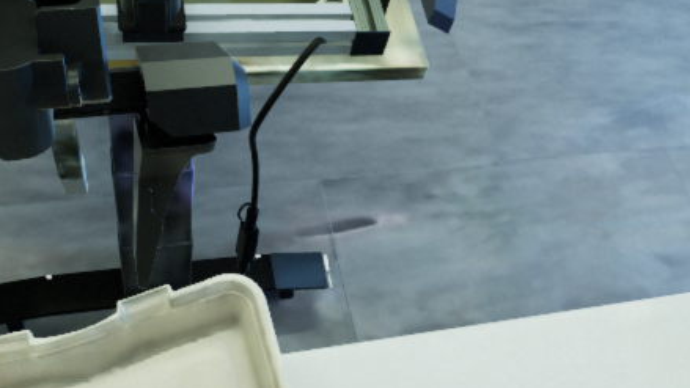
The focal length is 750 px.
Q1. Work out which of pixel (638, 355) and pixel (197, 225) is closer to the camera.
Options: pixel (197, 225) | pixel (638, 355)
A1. pixel (638, 355)

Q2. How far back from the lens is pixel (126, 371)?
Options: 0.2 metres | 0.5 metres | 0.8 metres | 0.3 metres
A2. 0.5 metres

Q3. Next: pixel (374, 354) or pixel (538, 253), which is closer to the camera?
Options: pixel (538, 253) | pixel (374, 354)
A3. pixel (374, 354)

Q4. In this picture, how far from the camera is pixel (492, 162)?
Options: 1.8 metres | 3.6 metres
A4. 1.8 metres

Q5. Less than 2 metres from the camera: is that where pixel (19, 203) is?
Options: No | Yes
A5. Yes

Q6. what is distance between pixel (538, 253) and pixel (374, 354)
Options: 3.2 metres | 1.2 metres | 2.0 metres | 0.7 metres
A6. 1.2 metres

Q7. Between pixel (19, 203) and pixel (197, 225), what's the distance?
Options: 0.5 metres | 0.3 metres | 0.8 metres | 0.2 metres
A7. 0.3 metres

